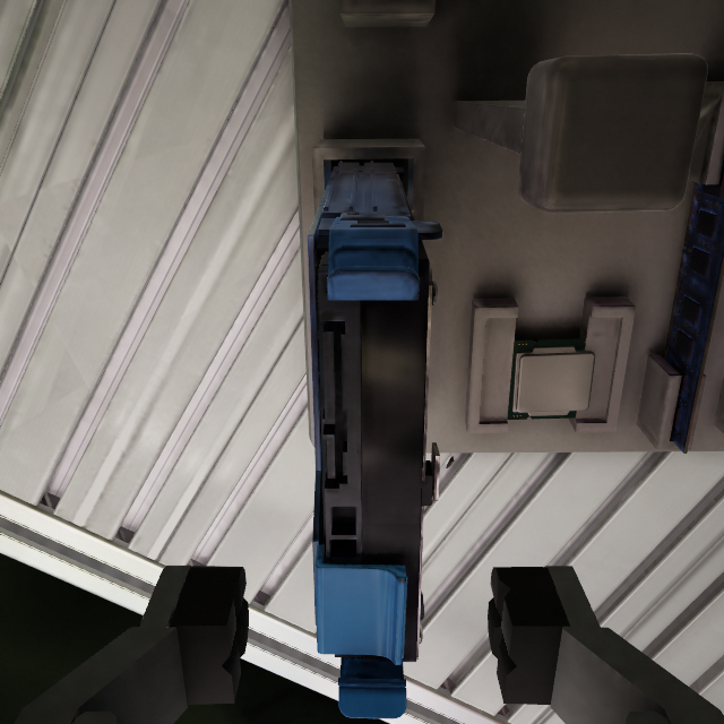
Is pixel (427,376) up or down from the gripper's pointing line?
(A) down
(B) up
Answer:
B
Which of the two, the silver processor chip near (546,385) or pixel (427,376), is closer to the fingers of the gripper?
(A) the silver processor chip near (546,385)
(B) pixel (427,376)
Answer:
B
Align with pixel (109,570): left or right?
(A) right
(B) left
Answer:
B
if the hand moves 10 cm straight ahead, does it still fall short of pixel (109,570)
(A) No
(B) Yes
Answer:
B
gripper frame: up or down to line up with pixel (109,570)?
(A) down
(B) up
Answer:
A
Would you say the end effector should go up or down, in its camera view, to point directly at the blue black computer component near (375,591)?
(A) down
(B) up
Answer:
A
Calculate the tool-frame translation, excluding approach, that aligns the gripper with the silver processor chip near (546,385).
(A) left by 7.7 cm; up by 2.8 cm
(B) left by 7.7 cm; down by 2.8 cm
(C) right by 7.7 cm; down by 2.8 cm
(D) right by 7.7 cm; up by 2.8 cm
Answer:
C
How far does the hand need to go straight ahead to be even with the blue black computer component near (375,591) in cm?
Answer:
1.7 cm.
